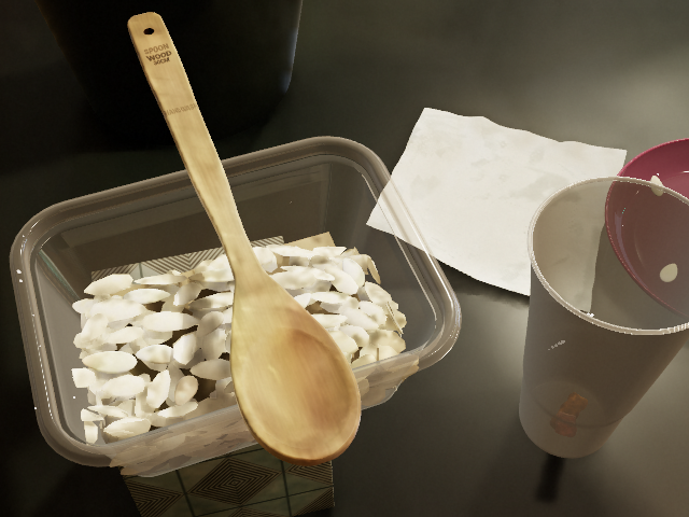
Camera distance of the wooden spoon located at (306, 389)?
A) 376 millimetres
B) 101 millimetres
C) 243 millimetres
D) 156 millimetres
A) 376 millimetres
Between the spot at (475, 455) and the pumpkin seed located at (162, 351), which is further from where the shot was taken?
A) the pumpkin seed located at (162, 351)
B) the spot at (475, 455)
B) the spot at (475, 455)
Between the spot at (418, 8) and the spot at (620, 516), which is further from where the shot was taken?
A) the spot at (418, 8)
B) the spot at (620, 516)
A) the spot at (418, 8)
Tell me the distance from the camera to the tall frosted cup located at (616, 275).
A) 247 millimetres
B) 538 millimetres
C) 1169 millimetres
D) 2544 millimetres
B) 538 millimetres
